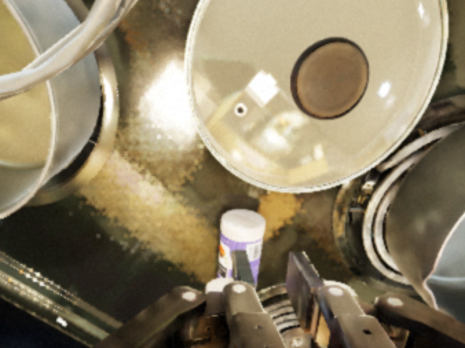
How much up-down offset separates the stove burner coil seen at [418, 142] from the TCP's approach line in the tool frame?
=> In the gripper frame, the vertical correction needed to align with the stove burner coil seen at [418, 142] is 48 millimeters up.
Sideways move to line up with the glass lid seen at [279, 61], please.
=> The left/right displacement of the glass lid seen at [279, 61] relative to the tool tip is 24 millimeters to the right.
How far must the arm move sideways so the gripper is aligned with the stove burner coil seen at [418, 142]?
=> The arm's lateral step to align the jaws with the stove burner coil seen at [418, 142] is 169 millimeters to the right.
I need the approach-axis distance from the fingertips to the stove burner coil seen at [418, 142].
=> To be level with the stove burner coil seen at [418, 142], the gripper must still advance 176 millimeters.
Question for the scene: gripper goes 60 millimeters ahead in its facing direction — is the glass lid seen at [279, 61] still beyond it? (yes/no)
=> Yes
